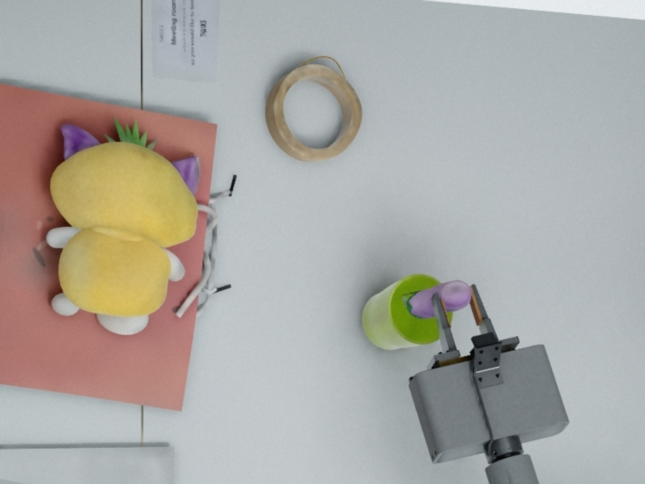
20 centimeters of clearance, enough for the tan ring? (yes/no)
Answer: Yes
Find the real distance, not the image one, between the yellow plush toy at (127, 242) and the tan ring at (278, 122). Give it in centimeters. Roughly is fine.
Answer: 25
